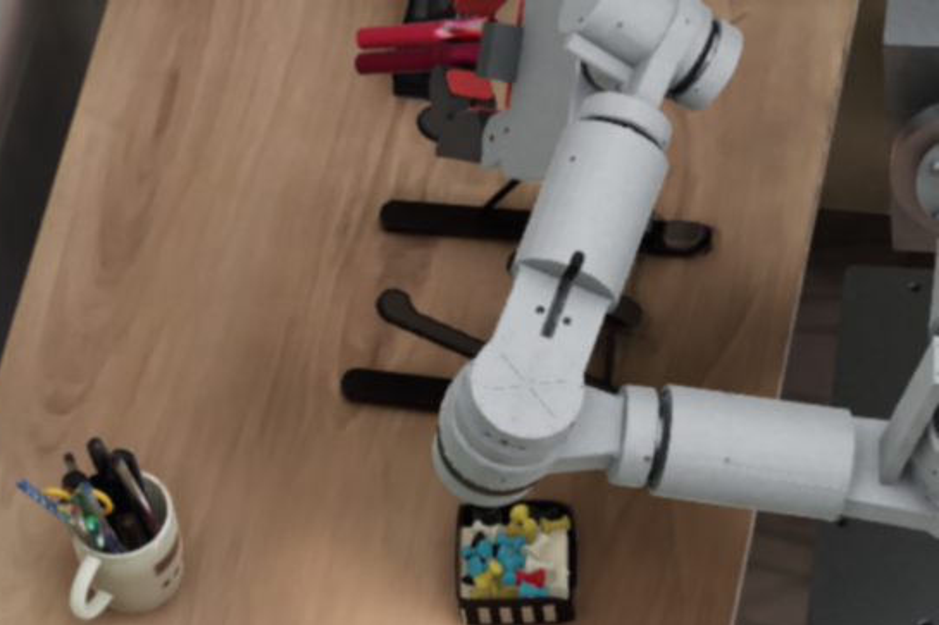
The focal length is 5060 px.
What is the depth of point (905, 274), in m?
4.29
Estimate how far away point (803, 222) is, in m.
3.91
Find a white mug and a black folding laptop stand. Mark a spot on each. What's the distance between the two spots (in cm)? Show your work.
White mug: at (154, 575), depth ~ 375.3 cm
Black folding laptop stand: at (398, 214), depth ~ 395.2 cm
Difference across the image ~ 33.3 cm
Depth difference = 395.2 - 375.3 = 19.9 cm
Distance = sqrt(difference across the image**2 + depth difference**2) = sqrt(33.3**2 + 19.9**2) = 38.8 cm
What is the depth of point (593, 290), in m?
3.26
